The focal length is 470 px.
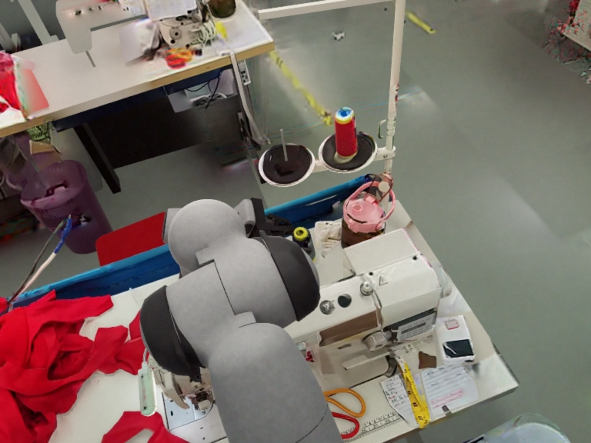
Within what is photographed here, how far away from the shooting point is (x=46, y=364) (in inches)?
40.60

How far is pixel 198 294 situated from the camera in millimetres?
525

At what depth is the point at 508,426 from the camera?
100.6cm

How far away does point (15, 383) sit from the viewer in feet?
3.225

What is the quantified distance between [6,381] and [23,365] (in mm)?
45

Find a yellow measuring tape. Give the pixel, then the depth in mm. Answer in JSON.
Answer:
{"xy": [422, 411], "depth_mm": 935}

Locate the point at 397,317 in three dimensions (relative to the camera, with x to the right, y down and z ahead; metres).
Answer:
(0.194, 0.183, 0.901)

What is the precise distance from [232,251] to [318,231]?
2.112 feet

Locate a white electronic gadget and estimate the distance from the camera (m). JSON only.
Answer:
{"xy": [456, 349], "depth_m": 0.980}

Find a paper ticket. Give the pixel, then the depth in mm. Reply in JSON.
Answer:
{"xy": [460, 388], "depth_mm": 962}

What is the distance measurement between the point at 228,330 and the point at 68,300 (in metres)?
0.822

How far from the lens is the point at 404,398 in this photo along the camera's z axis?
96.1 cm

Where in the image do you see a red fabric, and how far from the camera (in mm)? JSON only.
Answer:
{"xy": [28, 324], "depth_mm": 1059}

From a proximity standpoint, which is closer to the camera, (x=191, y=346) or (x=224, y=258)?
(x=191, y=346)

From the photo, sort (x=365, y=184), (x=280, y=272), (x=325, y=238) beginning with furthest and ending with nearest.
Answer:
(x=325, y=238) > (x=365, y=184) > (x=280, y=272)

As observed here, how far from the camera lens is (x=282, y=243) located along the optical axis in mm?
564

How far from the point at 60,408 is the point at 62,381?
0.053 metres

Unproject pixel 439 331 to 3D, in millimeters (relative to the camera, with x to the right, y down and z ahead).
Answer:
(308, 236, 1011)

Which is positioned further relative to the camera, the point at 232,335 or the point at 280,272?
the point at 280,272

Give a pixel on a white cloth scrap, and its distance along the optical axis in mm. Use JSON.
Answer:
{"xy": [325, 234], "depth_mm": 1210}

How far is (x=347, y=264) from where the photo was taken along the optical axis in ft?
3.180

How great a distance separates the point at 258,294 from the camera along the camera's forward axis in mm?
526
